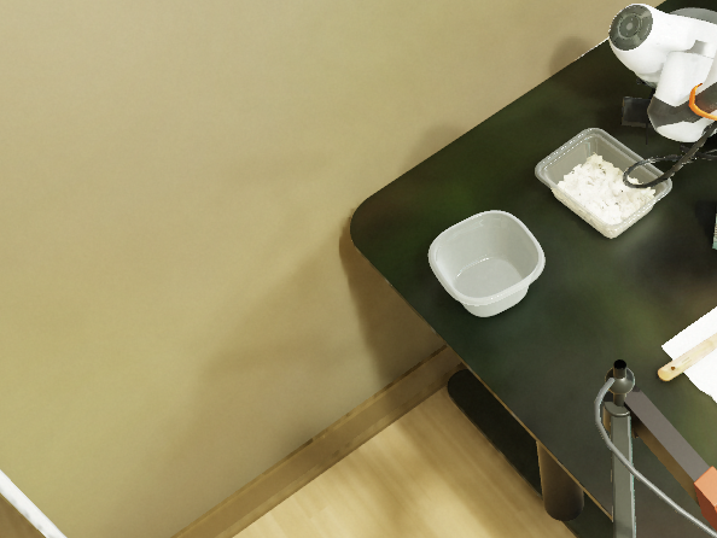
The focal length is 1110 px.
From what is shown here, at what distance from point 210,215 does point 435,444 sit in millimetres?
901

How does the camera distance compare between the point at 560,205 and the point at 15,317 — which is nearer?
the point at 15,317

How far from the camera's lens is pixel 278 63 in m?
1.62

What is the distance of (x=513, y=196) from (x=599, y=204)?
0.488ft

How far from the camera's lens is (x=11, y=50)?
135.6 centimetres

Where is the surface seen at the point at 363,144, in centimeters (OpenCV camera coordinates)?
(0.9, -20.8, 185.0)

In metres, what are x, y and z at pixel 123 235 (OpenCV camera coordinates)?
(-0.352, -0.050, 1.665)

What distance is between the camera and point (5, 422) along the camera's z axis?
1774 millimetres

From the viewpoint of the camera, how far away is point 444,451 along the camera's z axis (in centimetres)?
239.4

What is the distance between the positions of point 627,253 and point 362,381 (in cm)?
74.7

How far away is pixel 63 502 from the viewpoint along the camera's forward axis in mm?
1994

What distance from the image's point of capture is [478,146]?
6.399 ft

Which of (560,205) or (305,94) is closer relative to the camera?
(305,94)

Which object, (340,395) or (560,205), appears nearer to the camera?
(560,205)

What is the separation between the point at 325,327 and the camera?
6.964 feet

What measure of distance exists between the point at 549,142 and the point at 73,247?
2.724 ft

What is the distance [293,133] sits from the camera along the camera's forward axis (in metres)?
1.74
